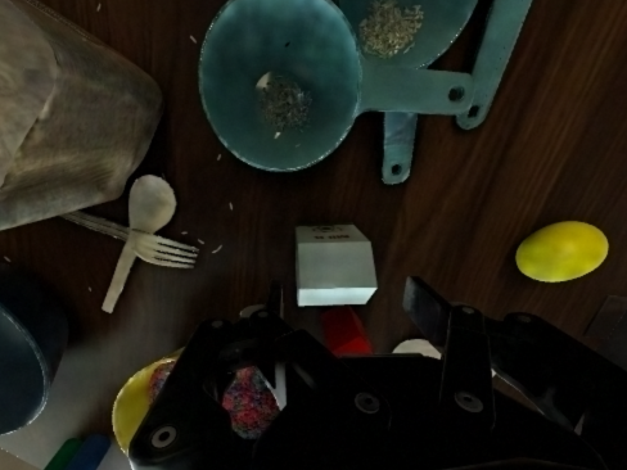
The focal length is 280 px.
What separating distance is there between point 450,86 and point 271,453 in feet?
0.66

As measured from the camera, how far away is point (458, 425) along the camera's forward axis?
0.07 meters

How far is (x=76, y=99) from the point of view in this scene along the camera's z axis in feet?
0.40

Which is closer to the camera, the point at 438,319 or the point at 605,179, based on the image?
the point at 438,319

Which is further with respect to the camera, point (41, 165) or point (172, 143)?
point (172, 143)

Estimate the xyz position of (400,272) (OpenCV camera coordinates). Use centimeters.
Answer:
(7.8, 3.8, 26.6)

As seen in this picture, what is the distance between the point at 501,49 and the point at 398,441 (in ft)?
0.79

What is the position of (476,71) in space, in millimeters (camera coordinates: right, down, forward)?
(106, -108, 211)

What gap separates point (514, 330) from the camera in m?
0.11

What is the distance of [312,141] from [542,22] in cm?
17.5

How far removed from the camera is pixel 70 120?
0.404 ft

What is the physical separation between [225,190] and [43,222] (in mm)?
163

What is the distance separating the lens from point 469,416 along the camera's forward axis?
2.57 inches

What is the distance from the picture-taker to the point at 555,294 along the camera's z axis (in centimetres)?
28.9

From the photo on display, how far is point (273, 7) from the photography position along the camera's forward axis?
0.17 meters

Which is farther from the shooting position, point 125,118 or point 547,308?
point 547,308

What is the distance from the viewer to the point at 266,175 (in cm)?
22.9
